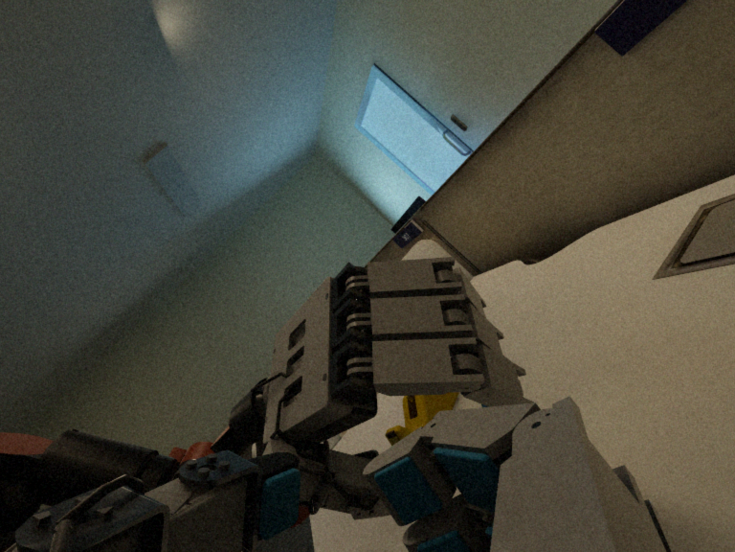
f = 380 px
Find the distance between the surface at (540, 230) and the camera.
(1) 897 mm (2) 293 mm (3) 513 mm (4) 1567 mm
1
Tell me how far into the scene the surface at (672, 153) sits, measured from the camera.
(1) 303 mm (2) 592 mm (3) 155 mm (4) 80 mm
2
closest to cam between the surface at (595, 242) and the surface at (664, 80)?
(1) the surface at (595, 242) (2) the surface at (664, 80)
2
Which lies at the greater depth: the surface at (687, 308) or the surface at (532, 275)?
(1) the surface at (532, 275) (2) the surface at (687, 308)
1
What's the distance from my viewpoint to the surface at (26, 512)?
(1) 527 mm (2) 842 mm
1
